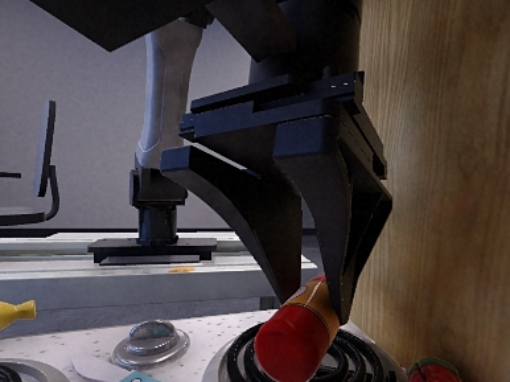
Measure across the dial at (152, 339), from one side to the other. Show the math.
Real span ≈ 2.6 cm
Opposite edges: (152, 318), (152, 355)
Span in pixels = 355 - 318 = 37 px
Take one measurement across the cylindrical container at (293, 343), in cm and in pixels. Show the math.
Real span ≈ 4.7 cm
Opposite edges: (265, 372), (331, 306)
Span in pixels = √((331 - 265)² + (372 - 306)²) = 93 px
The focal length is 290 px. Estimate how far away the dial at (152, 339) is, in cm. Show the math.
Distance = focal length · real span / span in pixels = 290 · 2.6 / 37 = 20.4 cm
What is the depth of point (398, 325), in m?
0.221
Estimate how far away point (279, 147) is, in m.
0.093
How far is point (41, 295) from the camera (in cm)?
32.4
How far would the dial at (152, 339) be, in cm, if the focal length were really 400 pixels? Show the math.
Distance = focal length · real span / span in pixels = 400 · 2.6 / 37 = 28.1 cm
